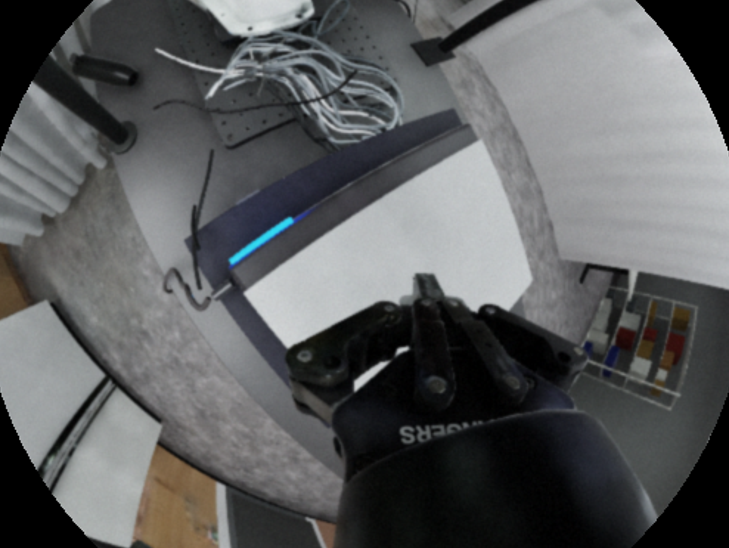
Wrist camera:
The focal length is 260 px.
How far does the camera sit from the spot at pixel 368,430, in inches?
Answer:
2.5 in
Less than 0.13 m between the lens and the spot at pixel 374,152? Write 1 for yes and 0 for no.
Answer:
0
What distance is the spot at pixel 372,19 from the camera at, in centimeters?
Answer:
34.0 cm
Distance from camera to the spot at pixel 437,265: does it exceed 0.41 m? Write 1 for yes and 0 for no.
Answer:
0
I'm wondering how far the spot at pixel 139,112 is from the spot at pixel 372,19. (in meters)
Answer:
0.440 m
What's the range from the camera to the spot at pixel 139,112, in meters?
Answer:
0.234 m
